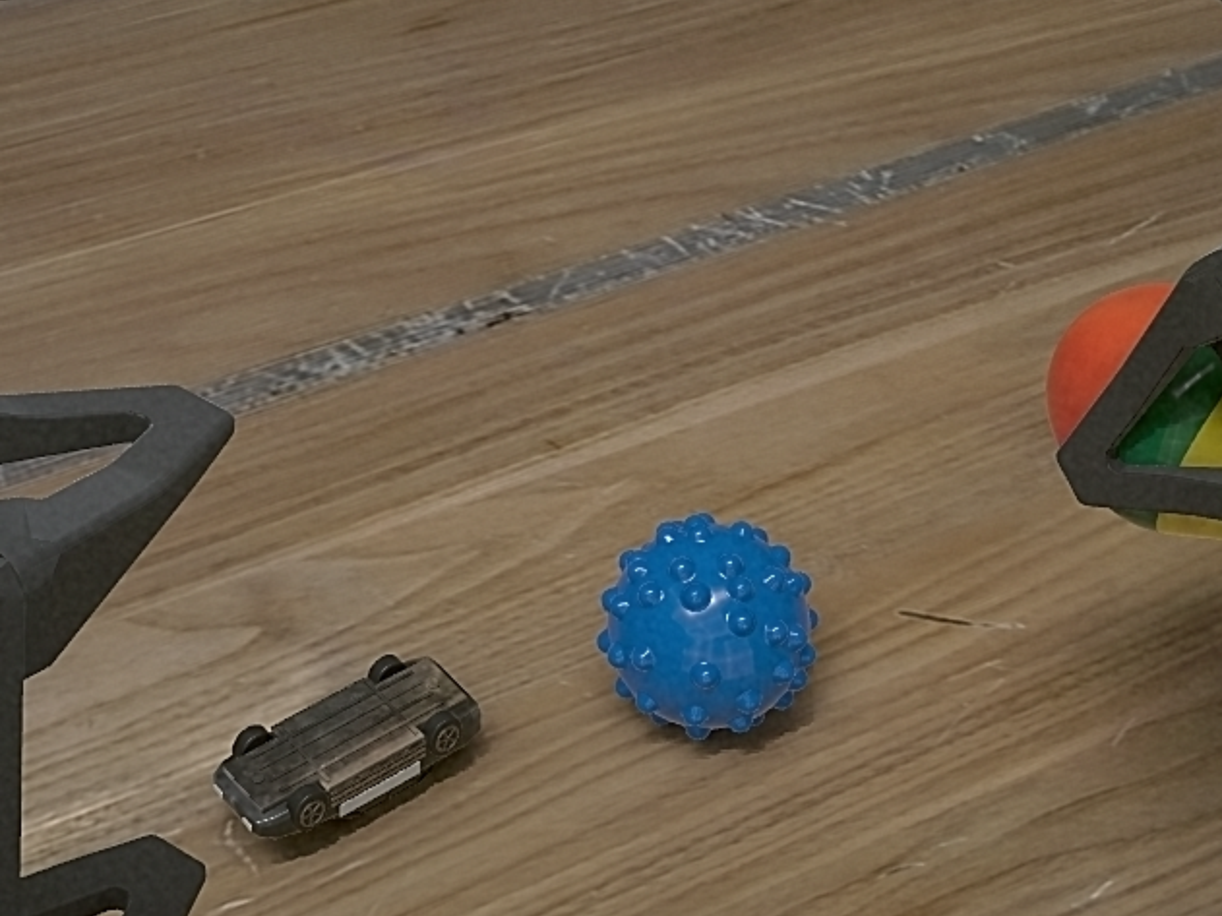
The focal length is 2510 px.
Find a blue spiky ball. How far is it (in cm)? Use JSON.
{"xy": [734, 624], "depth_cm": 68.0}
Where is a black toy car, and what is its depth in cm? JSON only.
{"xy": [330, 765], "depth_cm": 66.6}
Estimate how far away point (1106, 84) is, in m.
0.998
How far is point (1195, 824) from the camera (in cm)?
70.3
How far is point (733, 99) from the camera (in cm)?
97.1
